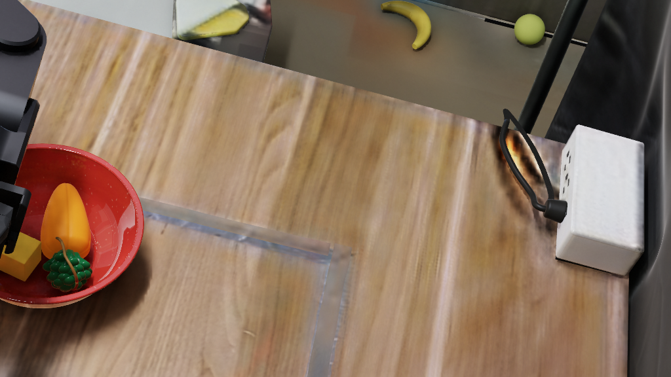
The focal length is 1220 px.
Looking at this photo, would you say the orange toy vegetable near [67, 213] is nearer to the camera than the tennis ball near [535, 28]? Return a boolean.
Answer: true
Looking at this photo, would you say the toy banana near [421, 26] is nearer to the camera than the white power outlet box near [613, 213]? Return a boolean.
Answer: false
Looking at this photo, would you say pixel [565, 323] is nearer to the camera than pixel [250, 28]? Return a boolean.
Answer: true
